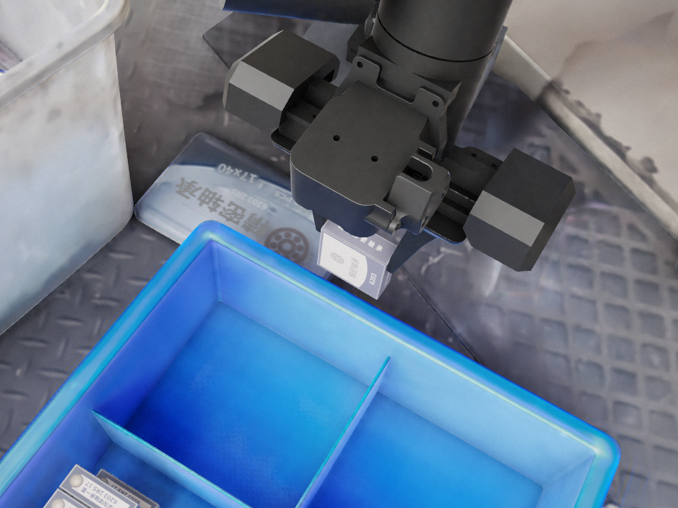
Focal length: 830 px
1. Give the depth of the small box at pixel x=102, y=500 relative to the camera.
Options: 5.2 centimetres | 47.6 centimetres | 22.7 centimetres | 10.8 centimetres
47.6 centimetres
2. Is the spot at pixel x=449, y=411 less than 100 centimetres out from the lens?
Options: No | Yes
Yes
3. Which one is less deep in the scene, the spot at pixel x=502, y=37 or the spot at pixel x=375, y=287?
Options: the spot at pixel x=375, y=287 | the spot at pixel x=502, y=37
the spot at pixel x=375, y=287
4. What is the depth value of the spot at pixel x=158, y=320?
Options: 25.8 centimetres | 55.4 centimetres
55.4 centimetres
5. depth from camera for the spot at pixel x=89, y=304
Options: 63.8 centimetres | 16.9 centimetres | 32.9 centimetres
63.8 centimetres
